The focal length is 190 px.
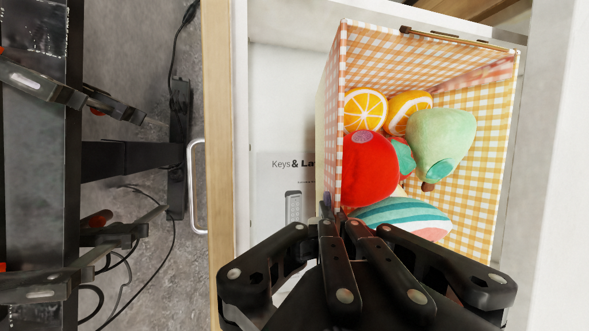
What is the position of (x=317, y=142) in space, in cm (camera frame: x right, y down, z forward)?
(2.7, -2.7, 22.1)

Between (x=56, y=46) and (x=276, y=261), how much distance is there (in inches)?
11.46

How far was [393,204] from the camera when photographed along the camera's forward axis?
0.183 m

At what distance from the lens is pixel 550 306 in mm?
201

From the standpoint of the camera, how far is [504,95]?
0.179 metres

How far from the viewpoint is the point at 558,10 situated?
17.5cm

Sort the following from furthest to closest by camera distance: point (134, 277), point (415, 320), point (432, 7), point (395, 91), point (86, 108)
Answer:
point (134, 277), point (86, 108), point (432, 7), point (395, 91), point (415, 320)

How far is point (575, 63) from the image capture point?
17.2 centimetres

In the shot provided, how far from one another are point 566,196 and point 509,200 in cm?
4.1

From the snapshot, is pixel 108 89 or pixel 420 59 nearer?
pixel 420 59

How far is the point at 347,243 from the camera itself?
4.74 inches

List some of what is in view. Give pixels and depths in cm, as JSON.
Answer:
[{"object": "green pear plush toy", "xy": [426, 137], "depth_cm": 18.2}]

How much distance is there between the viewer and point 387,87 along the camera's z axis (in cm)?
21.8

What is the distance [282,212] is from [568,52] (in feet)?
1.108

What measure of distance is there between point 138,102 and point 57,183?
825 millimetres

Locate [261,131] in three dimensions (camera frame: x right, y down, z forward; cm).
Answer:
(-4.6, -4.8, 26.2)

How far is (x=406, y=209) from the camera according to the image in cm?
17.7

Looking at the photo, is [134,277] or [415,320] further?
[134,277]
